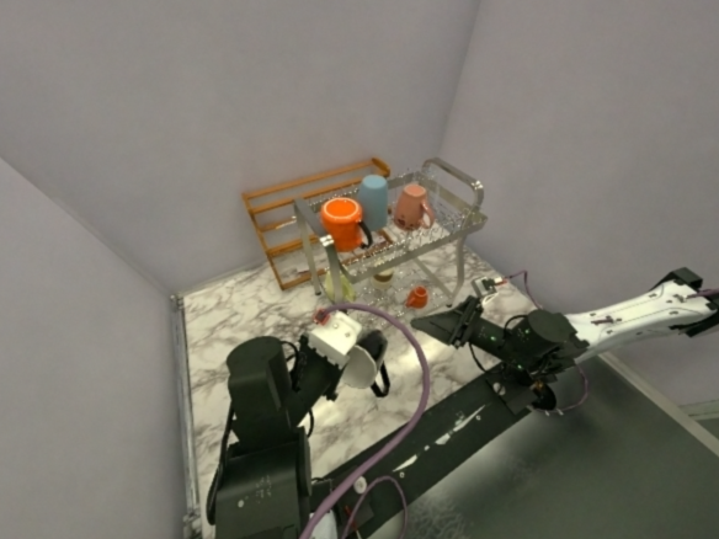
Judging by eye, the orange cup at (344,231) is 18 inches from the camera.
Comparing the brown wooden rack at (291,254) and the metal dish rack at (307,211), the more distant object is the brown wooden rack.
The straight-line distance between the metal dish rack at (307,211) and the orange cup at (344,231) is 4 inches.
The image puts the pink cup at (413,218) at a depth of 21 inches.
